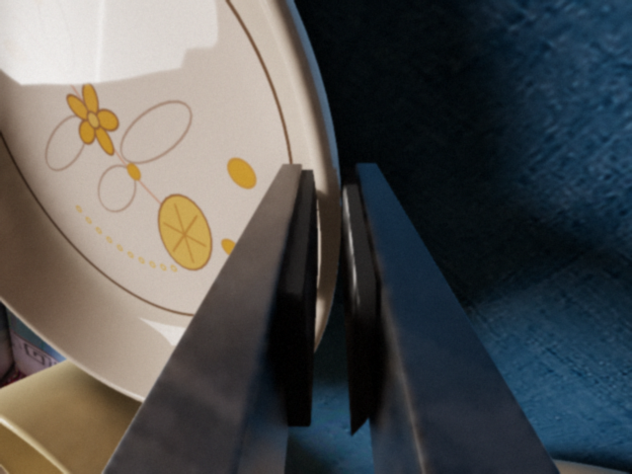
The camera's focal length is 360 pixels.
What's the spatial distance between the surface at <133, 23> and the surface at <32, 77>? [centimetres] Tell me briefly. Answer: That's roughly 5.7 cm.
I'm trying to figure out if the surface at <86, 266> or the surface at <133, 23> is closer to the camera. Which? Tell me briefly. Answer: It's the surface at <133, 23>.
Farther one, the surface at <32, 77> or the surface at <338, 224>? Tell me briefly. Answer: The surface at <32, 77> is the farther one.
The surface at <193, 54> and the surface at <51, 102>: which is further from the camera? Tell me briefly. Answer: The surface at <51, 102> is the farther one.
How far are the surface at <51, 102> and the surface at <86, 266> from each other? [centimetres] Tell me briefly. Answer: I get 7.3 cm.
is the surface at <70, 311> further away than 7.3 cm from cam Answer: yes
